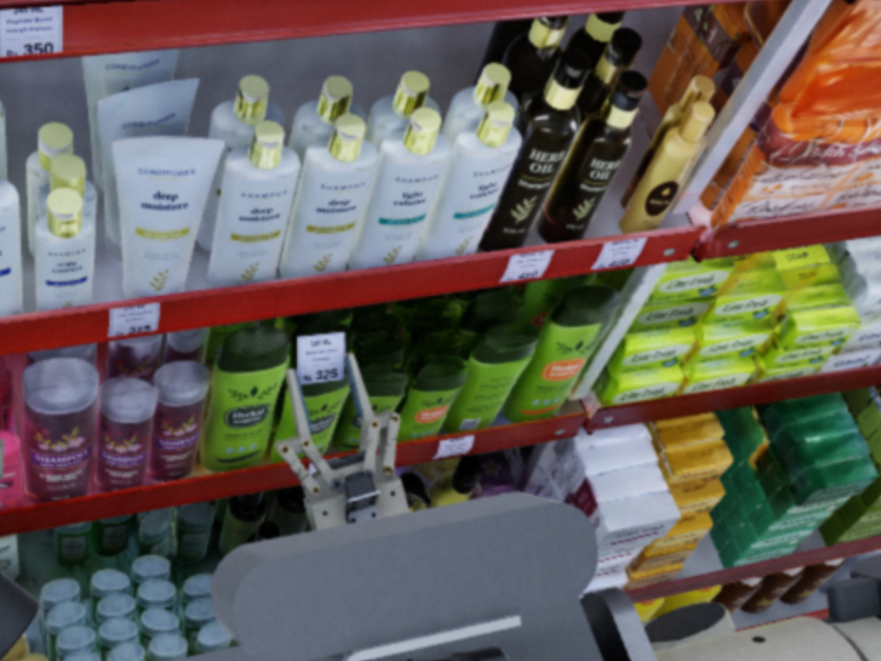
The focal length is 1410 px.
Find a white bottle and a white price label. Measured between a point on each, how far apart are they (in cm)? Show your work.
White bottle: at (238, 254), depth ≈ 110.0 cm
White price label: at (324, 362), depth ≈ 119.8 cm
Offset across the image ≈ 10.0 cm
Depth offset = 119.8 - 110.0 = 9.8 cm
Distance = √(offset across the image² + depth offset²) = √(10.0² + 9.8²) = 14.0 cm
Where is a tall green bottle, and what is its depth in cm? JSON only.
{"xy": [244, 399], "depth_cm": 130.5}
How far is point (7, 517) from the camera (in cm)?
134.7
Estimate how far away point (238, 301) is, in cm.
114.1
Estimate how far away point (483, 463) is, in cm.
169.1
